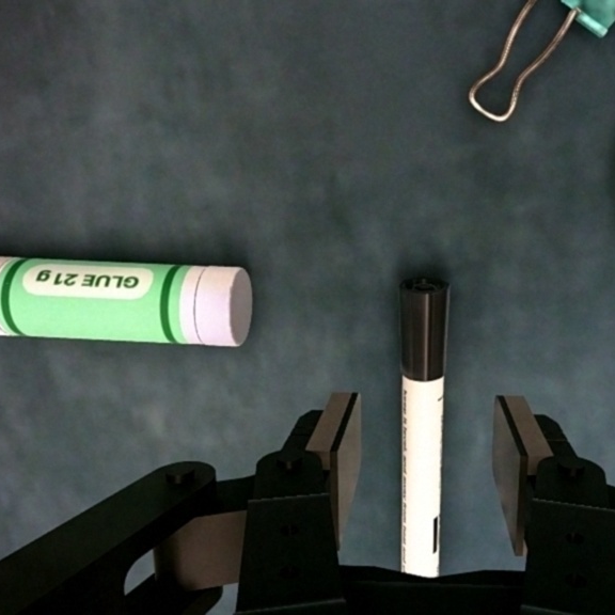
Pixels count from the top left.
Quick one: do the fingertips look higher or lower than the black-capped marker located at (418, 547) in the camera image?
higher
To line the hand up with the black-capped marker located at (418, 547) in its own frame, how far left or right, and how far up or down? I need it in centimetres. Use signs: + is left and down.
(0.2, 6.8)
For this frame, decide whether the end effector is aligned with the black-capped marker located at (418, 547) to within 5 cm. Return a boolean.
false
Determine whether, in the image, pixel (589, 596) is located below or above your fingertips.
below
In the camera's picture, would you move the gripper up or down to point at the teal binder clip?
up
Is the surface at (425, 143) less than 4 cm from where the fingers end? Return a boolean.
false
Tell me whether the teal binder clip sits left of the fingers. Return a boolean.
false
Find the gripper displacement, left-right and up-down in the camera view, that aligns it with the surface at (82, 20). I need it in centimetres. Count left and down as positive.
(10.1, -10.9)
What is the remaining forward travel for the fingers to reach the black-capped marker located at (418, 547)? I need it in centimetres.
5.5
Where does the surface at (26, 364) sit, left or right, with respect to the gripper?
left
